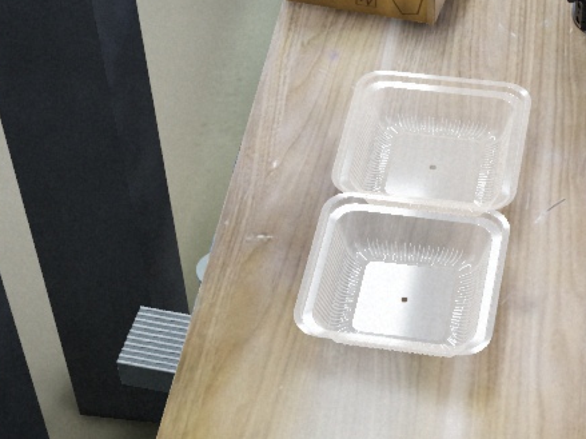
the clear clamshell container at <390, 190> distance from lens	1.36 m
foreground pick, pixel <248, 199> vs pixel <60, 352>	pixel <248, 199>
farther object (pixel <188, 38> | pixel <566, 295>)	pixel <188, 38>
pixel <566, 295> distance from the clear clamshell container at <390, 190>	0.18 m
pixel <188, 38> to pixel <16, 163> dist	0.97 m
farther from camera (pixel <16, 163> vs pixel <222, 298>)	pixel <16, 163>
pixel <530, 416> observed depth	1.20 m
